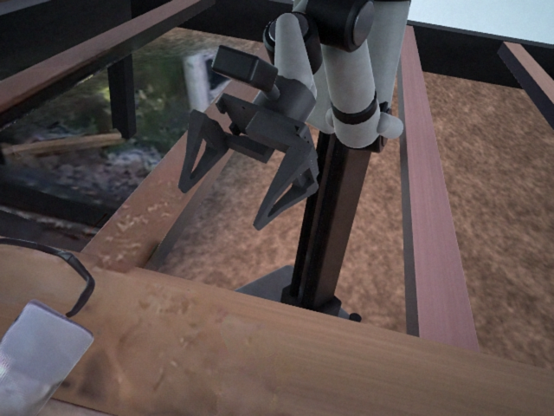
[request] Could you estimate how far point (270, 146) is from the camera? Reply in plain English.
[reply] Point (270, 146) sits about 44.6 cm away.
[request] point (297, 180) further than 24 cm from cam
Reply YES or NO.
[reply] YES
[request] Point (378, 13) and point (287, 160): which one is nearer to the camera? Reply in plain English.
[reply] Point (287, 160) is nearer.
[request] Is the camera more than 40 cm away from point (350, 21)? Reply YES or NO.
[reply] YES
